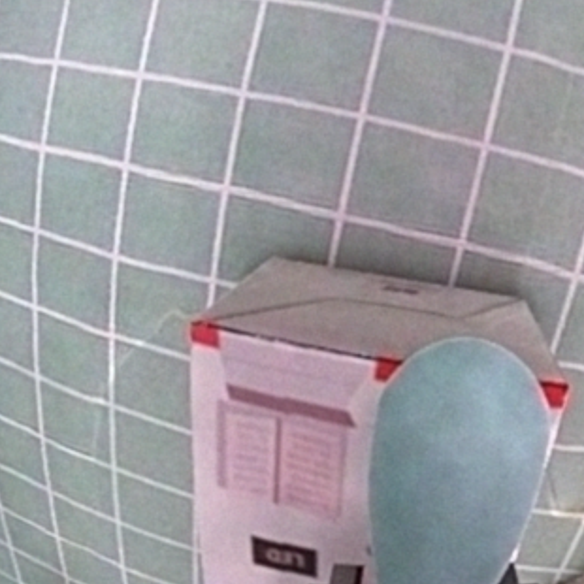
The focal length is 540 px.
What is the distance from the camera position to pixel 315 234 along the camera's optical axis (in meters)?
0.210

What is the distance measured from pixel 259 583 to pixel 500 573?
0.106 meters

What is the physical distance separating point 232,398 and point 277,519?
0.135ft

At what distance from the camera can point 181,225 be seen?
0.223m

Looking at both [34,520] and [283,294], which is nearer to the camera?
[283,294]

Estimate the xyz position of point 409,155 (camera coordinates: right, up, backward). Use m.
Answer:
(0.043, 0.051, -0.193)

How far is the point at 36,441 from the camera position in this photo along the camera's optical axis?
282 mm

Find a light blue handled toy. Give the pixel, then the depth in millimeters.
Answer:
(451, 432), 74 millimeters

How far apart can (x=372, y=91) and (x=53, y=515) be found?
0.298m

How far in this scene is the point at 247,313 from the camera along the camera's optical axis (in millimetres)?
151

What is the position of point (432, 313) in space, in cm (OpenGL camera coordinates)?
(4.4, -0.7, -16.8)

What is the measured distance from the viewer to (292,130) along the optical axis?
0.201 m

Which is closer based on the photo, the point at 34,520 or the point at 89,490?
the point at 89,490

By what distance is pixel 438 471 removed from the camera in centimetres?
7.4

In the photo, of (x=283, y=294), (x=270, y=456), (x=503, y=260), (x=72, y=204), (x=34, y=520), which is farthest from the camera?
(x=34, y=520)

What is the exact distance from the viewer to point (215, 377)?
5.67 inches

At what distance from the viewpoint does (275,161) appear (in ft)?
0.676

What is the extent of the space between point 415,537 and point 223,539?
3.98 inches
